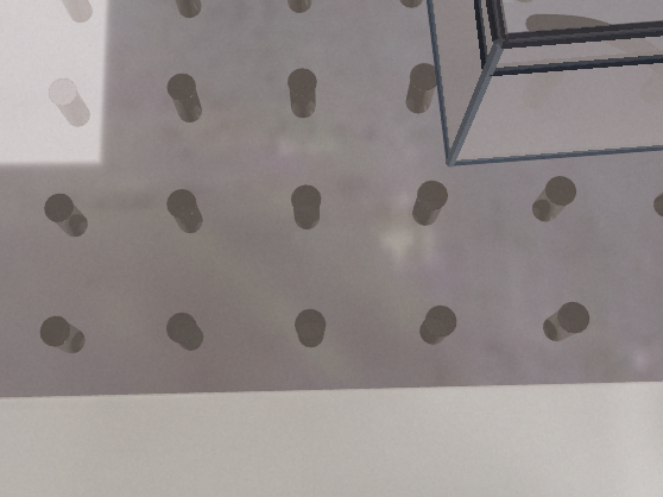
Estimate how far from the lens the spot at pixel 114,436 is.
Answer:
about 19.5 centimeters
what's the real distance the spot at pixel 415,472 to the spot at pixel 114,436
Answer:
about 5.5 centimeters
Along the viewing direction, how far away is the spot at pixel 580,413?
Answer:
about 19.7 centimeters
Compute the depth of the spot at pixel 358,436 in camera coordinates.
Answer:
about 19.5 centimeters
Please estimate how far the spot at pixel 580,413 lies from the spot at pixel 33,439.
Answer:
about 10.1 centimeters
distance from camera to the spot at pixel 144,429?
Answer:
about 19.5 centimeters
